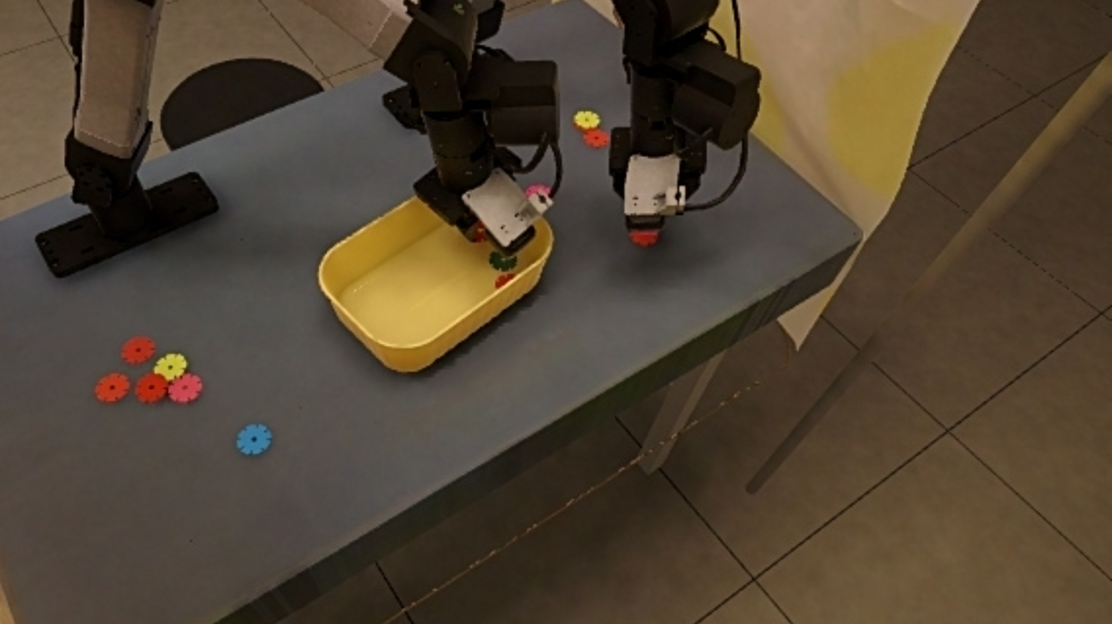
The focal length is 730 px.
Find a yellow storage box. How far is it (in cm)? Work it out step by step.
Pixel: (441, 276)
Edges: (397, 207), (483, 324)
Span in pixels = sqrt((483 - 397)**2 + (324 - 207)**2) = 145 px
Real span ~ 16.5 cm
Depth = focal length * real span / span in pixels = 730 * 16.5 / 145 = 83.1 cm
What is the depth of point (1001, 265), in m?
1.89
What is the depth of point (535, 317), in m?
0.83
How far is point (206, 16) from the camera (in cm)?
233.5
